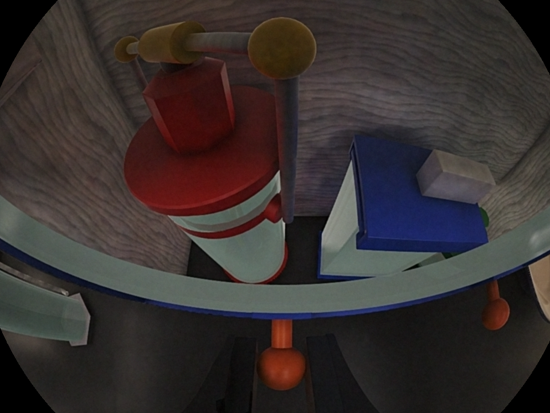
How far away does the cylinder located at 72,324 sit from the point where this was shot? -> ~4.5 inches
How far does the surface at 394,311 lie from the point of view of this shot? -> ~5.9 inches
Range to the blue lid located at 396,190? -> ~2.9 inches
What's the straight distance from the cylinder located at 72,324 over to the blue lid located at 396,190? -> ~11.4 inches
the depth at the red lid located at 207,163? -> ~2.0 inches
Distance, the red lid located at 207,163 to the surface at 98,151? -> ~2.7 inches
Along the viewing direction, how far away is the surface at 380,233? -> ~2.6 inches
